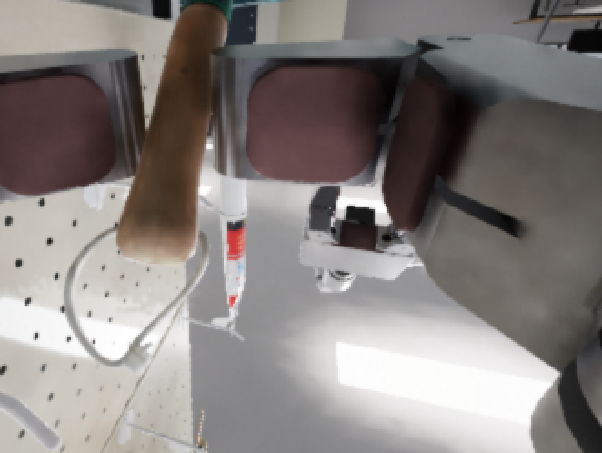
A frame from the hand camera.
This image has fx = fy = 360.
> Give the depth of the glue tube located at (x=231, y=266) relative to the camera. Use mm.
approximately 452 millimetres
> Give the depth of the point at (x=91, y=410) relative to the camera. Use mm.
approximately 295 millimetres
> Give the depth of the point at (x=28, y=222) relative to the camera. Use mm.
approximately 182 millimetres
